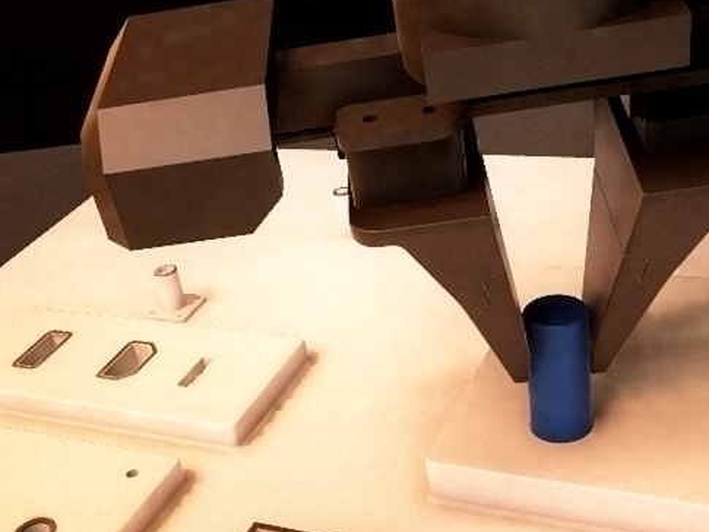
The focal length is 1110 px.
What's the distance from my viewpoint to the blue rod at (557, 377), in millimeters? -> 276
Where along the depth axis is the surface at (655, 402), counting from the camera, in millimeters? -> 295
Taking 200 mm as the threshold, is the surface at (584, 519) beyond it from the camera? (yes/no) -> yes
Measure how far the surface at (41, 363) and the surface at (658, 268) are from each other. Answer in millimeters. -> 220
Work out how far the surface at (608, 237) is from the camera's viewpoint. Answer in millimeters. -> 253
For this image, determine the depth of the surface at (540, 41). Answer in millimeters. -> 205
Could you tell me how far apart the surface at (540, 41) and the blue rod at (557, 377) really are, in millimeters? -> 100
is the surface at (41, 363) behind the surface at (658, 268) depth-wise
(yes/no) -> yes
